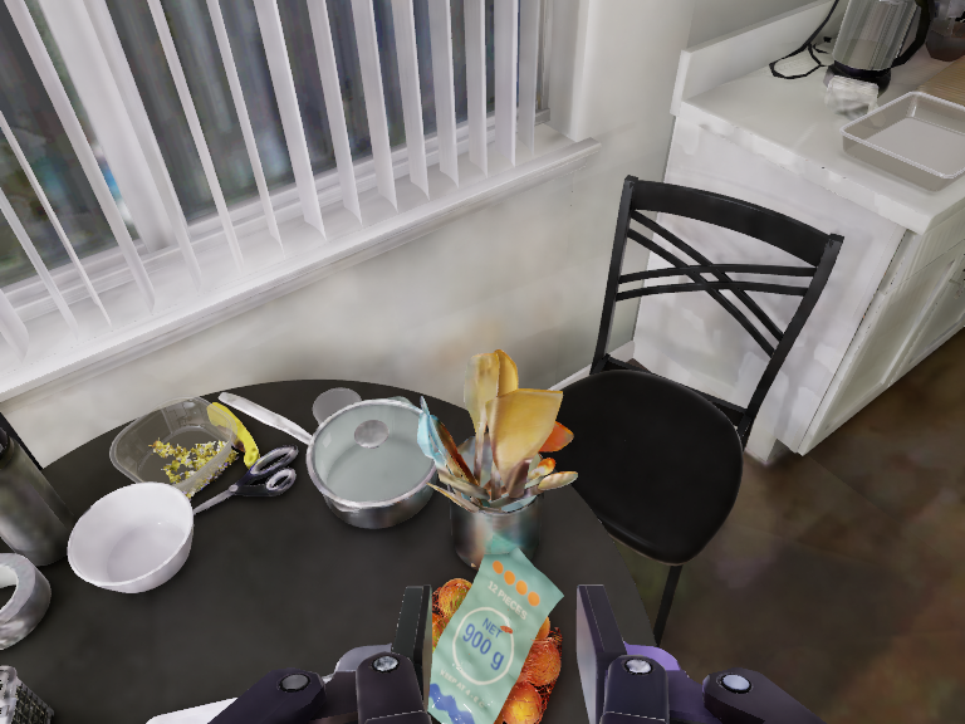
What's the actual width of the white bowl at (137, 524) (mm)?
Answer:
165 mm.
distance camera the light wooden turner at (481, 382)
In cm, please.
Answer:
95.9 cm.
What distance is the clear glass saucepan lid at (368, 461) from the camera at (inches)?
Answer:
40.1 in.
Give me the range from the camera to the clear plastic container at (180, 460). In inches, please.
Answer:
44.7 in.
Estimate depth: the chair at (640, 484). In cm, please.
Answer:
142.8 cm.
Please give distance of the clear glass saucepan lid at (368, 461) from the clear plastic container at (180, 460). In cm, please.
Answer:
34.3 cm.
